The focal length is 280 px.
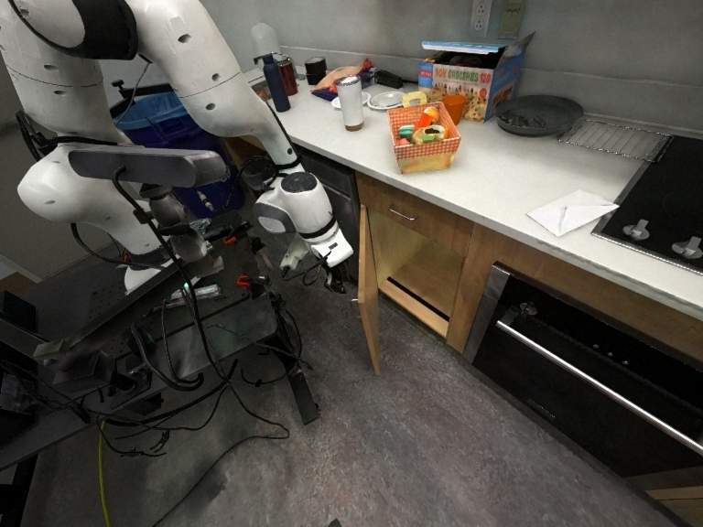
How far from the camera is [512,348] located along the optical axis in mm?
891

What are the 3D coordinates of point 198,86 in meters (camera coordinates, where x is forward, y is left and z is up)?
(0.416, 0.226, 0.261)

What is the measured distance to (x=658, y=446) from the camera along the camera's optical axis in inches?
27.29

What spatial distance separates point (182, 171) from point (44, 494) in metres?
1.859

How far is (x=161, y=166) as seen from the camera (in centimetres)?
25.1

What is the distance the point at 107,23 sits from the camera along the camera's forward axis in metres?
0.338

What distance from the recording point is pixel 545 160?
0.776 metres

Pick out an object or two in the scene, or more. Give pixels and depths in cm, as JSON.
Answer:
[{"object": "oven door", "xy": [568, 395], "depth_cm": 82.6}, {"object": "basket", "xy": [433, 156], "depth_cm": 78.2}, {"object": "dark blue bottle", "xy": [279, 102], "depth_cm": 129.2}, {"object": "dark gray round dish", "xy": [556, 115], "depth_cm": 91.5}, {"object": "cabinet door", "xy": [364, 247], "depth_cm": 93.3}]

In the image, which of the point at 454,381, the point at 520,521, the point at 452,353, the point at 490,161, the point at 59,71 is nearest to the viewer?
the point at 59,71

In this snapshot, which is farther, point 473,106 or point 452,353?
point 452,353

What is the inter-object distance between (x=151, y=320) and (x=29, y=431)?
31.4 cm

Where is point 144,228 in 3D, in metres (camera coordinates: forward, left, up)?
(0.652, 0.479, 0.081)

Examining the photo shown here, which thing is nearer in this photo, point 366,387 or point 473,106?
point 473,106

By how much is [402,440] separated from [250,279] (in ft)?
2.953

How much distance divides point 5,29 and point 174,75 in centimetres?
20.9

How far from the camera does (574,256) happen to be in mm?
567

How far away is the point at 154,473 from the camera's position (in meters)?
1.198

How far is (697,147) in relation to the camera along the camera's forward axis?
70.2 centimetres
